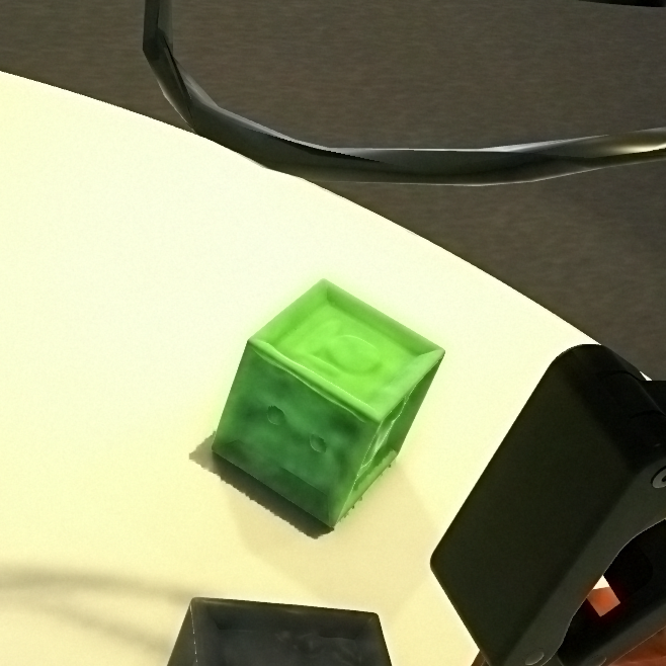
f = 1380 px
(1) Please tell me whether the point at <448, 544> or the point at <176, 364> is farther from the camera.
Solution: The point at <176, 364>
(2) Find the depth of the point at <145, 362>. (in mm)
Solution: 523 mm
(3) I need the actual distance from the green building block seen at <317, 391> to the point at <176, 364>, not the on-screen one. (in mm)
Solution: 85 mm
